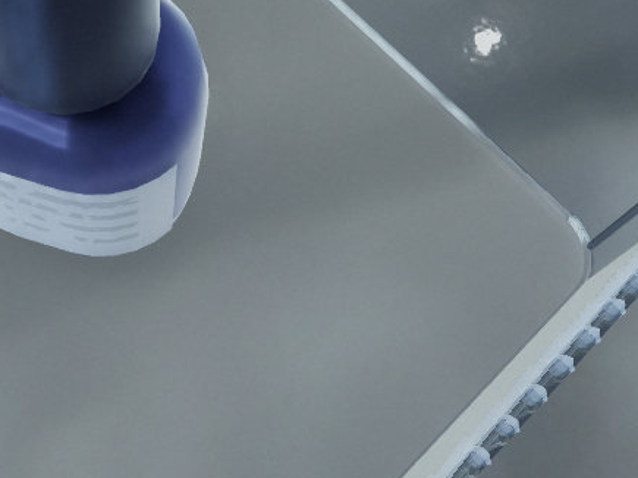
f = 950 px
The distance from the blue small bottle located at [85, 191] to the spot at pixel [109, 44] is 2.3 cm.
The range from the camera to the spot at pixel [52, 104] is 9.7 cm.
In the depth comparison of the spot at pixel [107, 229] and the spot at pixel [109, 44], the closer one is the spot at pixel [109, 44].
